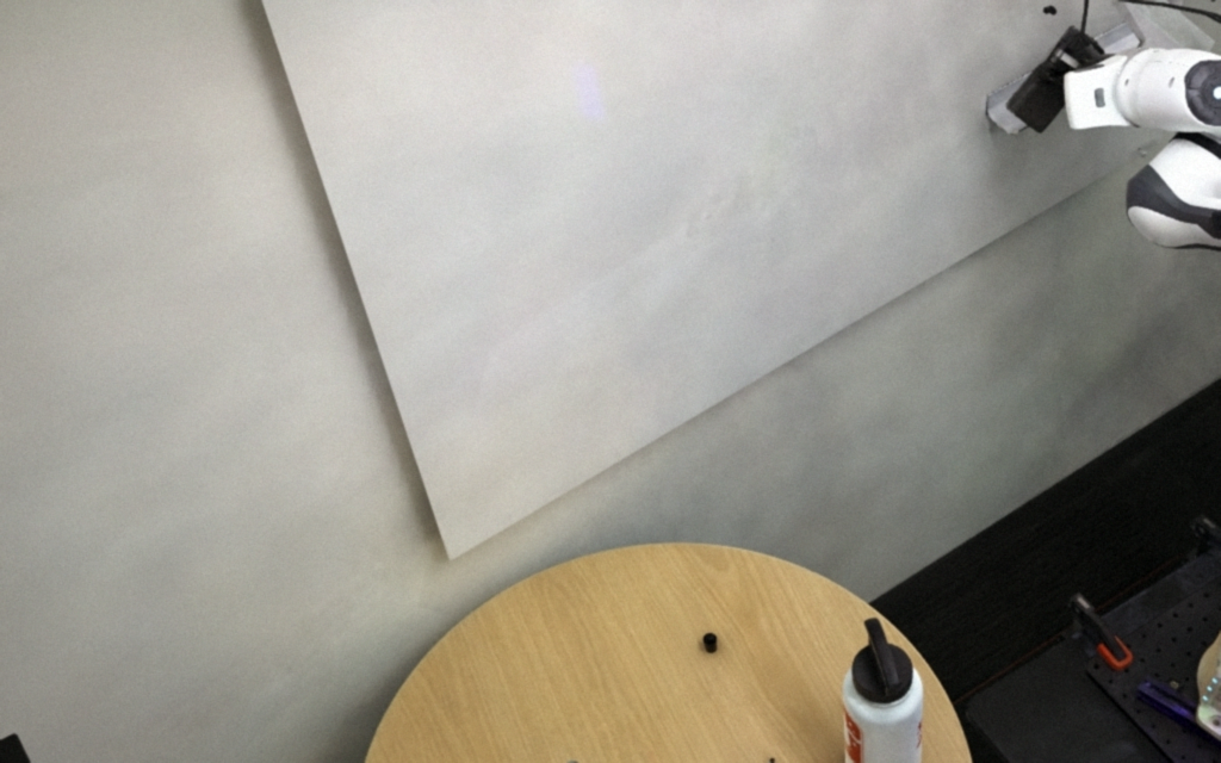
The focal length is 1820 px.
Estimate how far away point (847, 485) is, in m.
2.867
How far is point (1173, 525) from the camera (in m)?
3.213
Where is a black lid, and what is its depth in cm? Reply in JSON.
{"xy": [890, 672], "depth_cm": 199.4}
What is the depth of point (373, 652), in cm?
243.2
